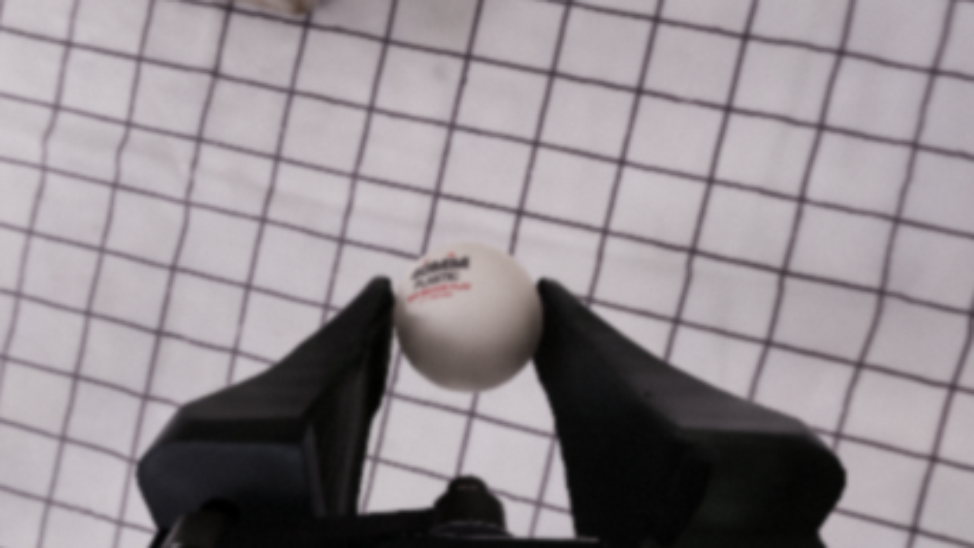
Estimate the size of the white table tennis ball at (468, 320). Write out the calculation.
Physical span ≈ 3.7 cm
Edge pixels: (468, 242), (468, 393)
Span in pixels = 393 - 242 = 151 px
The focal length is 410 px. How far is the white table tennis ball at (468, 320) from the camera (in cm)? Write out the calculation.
Depth = focal length * physical span / span in pixels = 410 * 3.7 / 151 = 10.0 cm
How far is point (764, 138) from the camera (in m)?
0.219
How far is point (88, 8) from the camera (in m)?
0.249
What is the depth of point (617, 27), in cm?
22.6
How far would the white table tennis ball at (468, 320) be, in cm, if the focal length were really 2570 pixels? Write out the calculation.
Depth = focal length * physical span / span in pixels = 2570 * 3.7 / 151 = 63.0 cm
